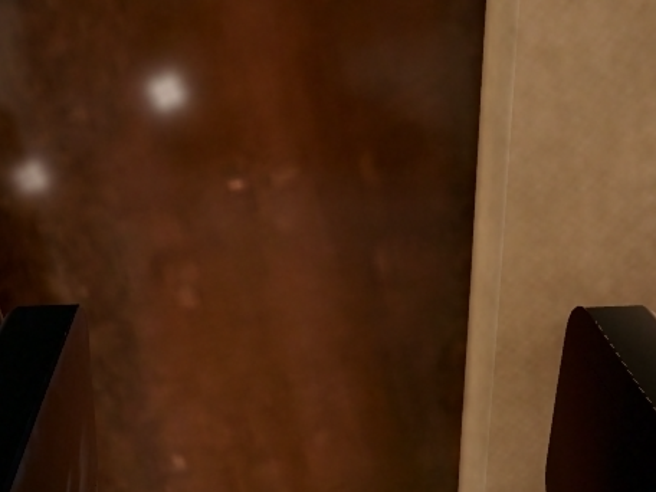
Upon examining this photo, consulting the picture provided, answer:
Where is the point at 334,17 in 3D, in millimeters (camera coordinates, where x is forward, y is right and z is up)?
(180, 1, 46)

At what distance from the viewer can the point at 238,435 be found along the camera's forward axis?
0.216m

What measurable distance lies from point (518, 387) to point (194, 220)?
82 millimetres

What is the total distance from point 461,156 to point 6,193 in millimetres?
97

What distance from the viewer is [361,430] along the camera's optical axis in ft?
0.712

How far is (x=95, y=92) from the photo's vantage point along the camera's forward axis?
18.2 cm

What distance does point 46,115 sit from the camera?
183mm

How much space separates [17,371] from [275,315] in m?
0.141

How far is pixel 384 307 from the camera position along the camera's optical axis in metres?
0.205

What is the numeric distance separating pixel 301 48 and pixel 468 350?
77mm

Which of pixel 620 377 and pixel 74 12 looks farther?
pixel 74 12

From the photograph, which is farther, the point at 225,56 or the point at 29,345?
the point at 225,56

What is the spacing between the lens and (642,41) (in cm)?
17.9

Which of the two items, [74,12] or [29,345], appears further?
[74,12]

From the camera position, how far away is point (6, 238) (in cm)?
19.3

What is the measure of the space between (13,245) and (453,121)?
9.9 cm

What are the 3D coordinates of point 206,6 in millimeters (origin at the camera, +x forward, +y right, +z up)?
(177, -24, 48)

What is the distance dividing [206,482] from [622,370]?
0.552ft

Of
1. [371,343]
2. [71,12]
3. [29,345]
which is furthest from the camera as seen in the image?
[371,343]

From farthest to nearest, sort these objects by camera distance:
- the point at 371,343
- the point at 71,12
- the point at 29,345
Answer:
1. the point at 371,343
2. the point at 71,12
3. the point at 29,345

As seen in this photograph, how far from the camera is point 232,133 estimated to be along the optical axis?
0.187 metres

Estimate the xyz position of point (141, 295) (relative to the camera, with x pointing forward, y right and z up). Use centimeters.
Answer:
(20.0, -4.2, -1.1)

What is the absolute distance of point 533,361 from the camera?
20.4 cm
